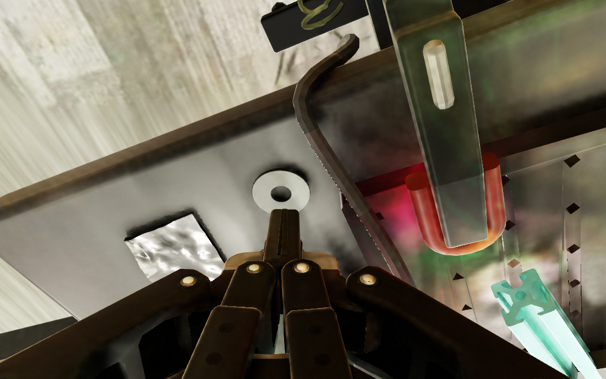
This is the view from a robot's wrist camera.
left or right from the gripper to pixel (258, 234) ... left
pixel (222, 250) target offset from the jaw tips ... 32 mm to the left, then 27 mm down, then 27 mm forward
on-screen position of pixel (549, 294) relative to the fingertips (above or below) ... below
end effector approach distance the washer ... 14 mm
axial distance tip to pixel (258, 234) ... 25 mm
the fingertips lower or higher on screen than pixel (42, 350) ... higher
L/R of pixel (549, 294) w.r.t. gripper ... right
